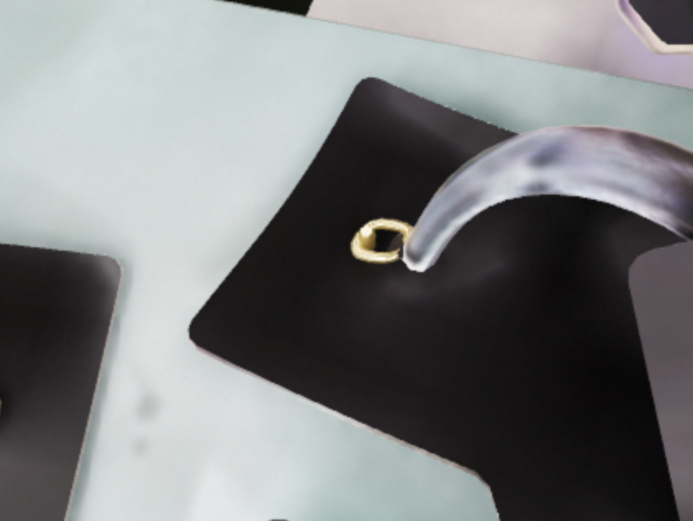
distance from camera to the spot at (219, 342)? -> Looking through the camera, the spot at (219, 342) is about 25.2 centimetres away.
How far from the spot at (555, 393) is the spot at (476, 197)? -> In the real scene, the spot at (476, 197) and the spot at (555, 393) are separated by 6.2 centimetres, point to point.
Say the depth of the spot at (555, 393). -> In camera coordinates, the spot at (555, 393) has a depth of 22.4 centimetres.
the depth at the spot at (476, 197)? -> The range from the camera to the spot at (476, 197) is 21.8 centimetres.
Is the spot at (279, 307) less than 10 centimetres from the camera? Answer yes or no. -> no
